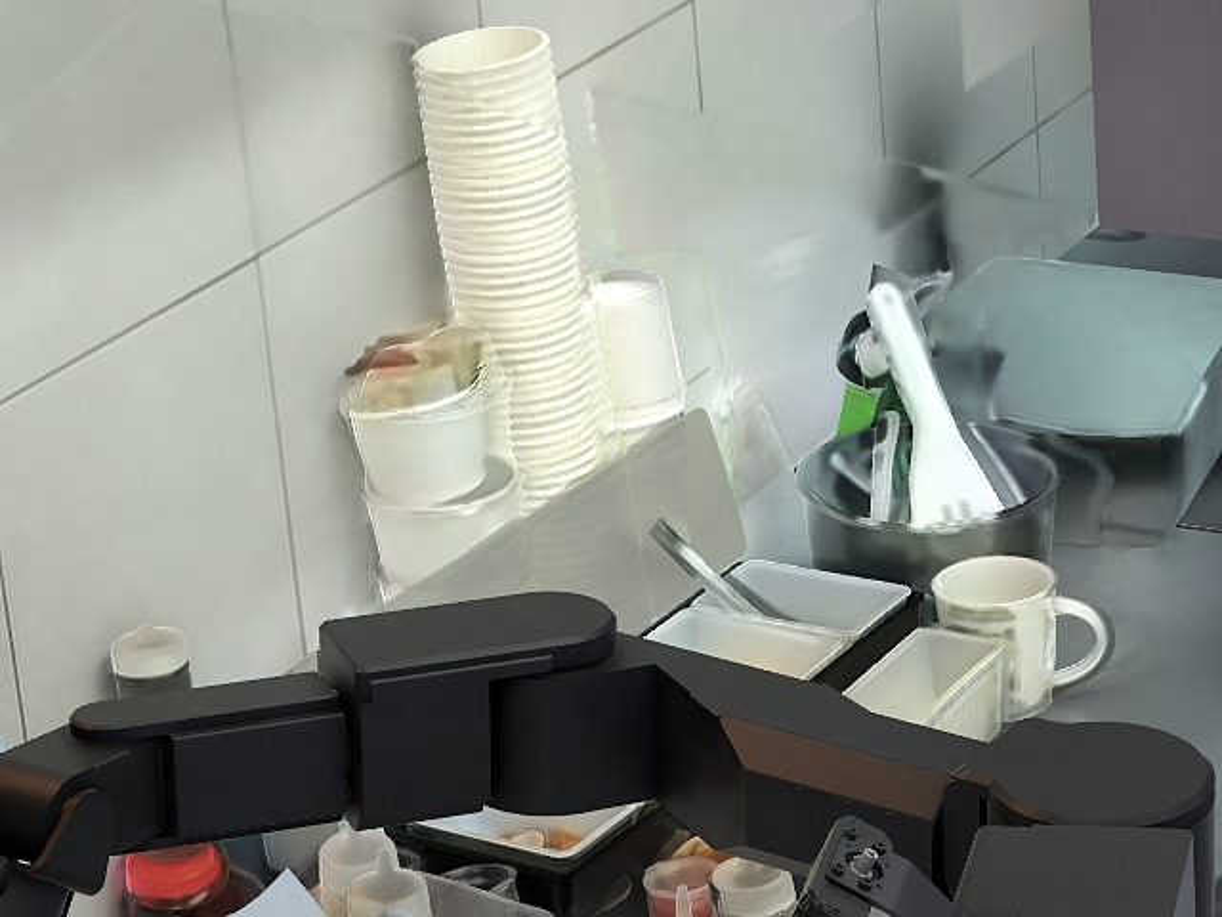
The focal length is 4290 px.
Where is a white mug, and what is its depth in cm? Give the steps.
Location: (1005, 602)
Opposite edges: (985, 556), (1067, 687)
Span in pixels = sqrt((1067 - 985)^2 + (687 - 556)^2) = 155 px
Real span: about 11.4 cm
Depth = focal length * real span / span in pixels = 4290 * 11.4 / 155 = 315.5 cm
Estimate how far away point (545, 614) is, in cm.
246.5
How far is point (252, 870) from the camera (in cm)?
284.1
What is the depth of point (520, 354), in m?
3.01
